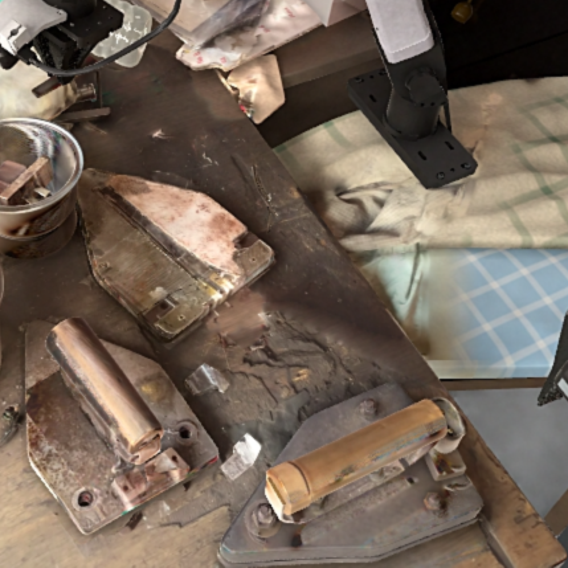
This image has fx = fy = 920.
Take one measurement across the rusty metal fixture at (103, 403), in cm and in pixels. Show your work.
True span: about 15.5 cm
Edges: (27, 456), (159, 365)
Span in pixels = sqrt((159 - 27)^2 + (456 - 365)^2) = 160 px
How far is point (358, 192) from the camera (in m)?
1.17
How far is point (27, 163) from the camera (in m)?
1.05
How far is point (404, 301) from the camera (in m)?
1.09
